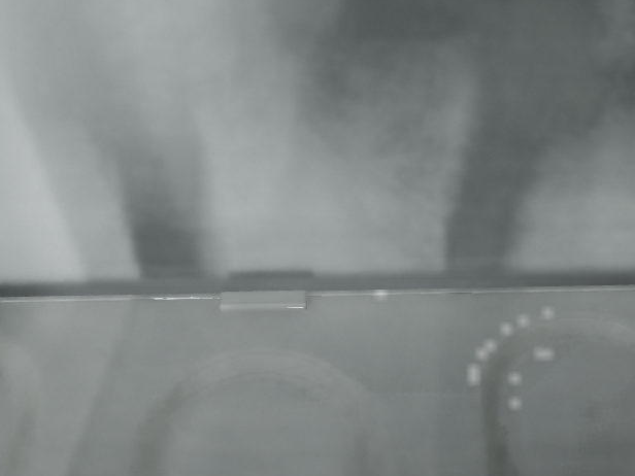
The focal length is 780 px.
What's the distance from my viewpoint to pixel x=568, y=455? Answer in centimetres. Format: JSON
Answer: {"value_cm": 18.3}
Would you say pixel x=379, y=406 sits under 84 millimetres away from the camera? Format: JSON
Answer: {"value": false}
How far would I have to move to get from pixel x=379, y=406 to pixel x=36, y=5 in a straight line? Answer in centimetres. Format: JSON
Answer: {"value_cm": 12.3}
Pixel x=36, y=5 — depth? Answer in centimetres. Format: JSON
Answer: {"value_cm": 17.7}
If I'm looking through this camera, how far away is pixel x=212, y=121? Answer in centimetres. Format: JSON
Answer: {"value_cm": 19.4}
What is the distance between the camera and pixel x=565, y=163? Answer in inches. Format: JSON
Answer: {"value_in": 8.0}
